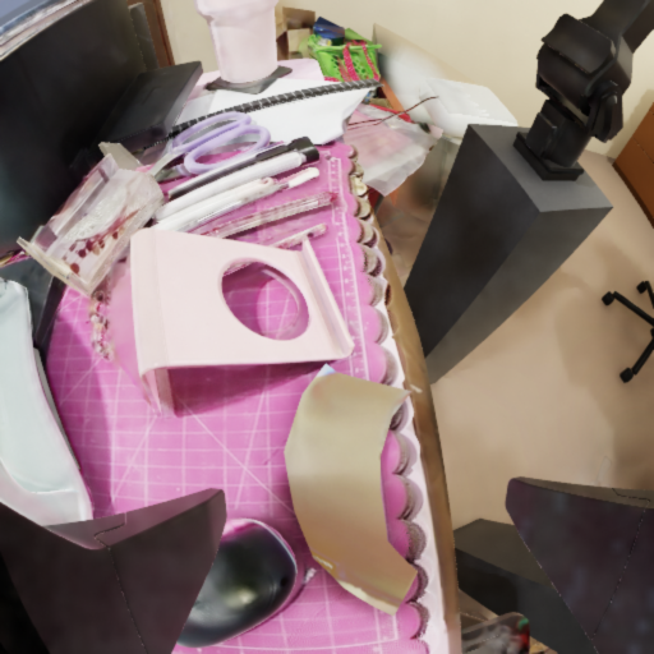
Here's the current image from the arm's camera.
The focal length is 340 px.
camera to the clear pen seen at <279, 213> distance pls
Measure in inches.
Answer: 9.0 inches
camera to the clear holder seen at <109, 194> distance pls
Measure in inches.
Answer: 8.0 inches
camera to pixel <281, 391> distance pls
Measure in inches.
Answer: 7.4 inches
camera to the pink phone stand seen at <189, 308> distance pls
Measure in inches.
Answer: 5.8 inches
